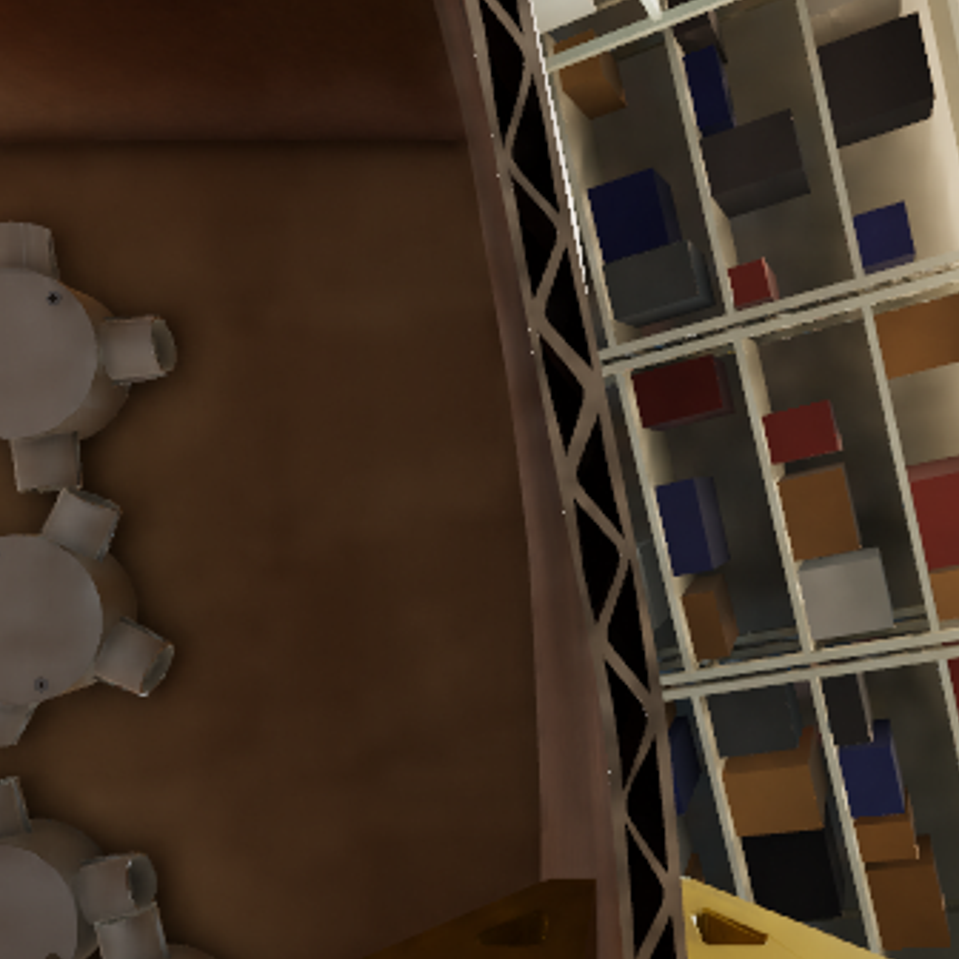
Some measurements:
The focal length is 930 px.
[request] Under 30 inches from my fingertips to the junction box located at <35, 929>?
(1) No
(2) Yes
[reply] (2)
